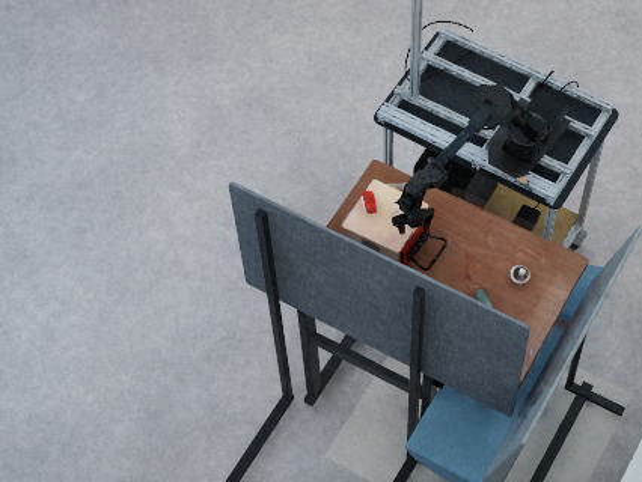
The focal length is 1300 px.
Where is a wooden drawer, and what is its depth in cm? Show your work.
Pixel: (410, 246)
Endpoints: (407, 240), (437, 259)
Size in pixels = √((437 − 407)² + (259 − 240)²) = 36 px
True size ≈ 8.9 cm
Depth = focal length × true size ÷ size in pixels = 1300 × 8.9 ÷ 36 = 321.4 cm
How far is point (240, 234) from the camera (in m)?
3.043
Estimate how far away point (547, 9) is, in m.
4.478
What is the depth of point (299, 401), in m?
3.706
